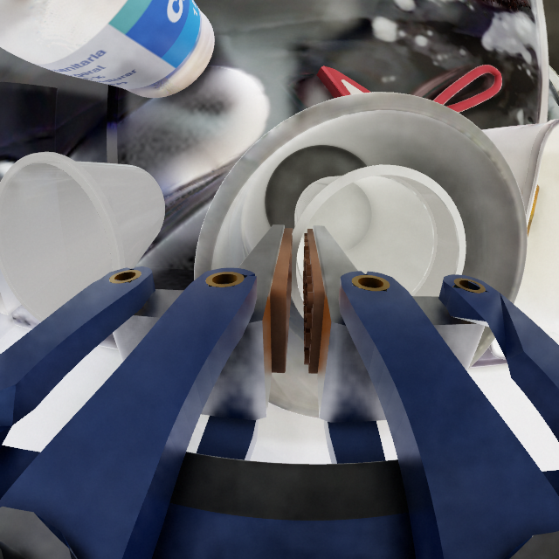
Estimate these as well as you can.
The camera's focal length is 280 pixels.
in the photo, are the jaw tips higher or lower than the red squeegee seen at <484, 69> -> lower
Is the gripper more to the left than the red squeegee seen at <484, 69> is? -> yes
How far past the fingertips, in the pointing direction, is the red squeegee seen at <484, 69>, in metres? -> 0.12 metres
